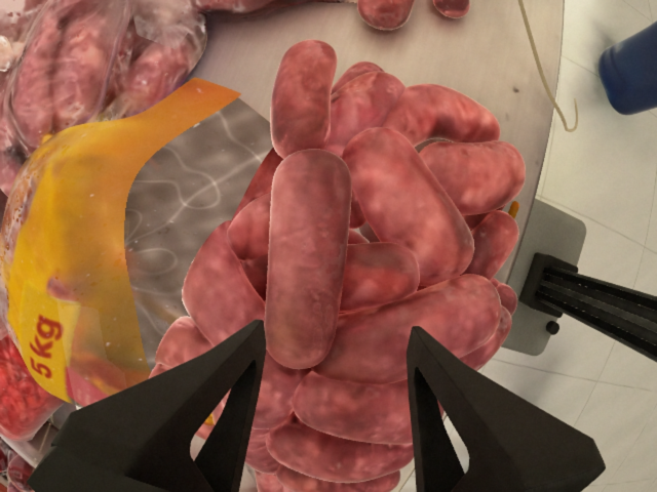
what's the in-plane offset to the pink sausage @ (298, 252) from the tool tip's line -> 19 mm to the left, then 12 mm up.
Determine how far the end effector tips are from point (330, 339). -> 41 mm.
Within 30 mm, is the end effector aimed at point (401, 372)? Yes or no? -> No.
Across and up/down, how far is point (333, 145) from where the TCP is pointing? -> 6 mm to the left, then 51 mm up.
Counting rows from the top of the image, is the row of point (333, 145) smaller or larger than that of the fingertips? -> Smaller.
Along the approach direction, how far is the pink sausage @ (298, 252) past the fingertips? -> 41 mm.
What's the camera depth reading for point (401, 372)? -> 150 mm.
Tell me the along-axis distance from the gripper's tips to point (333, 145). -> 100 mm.
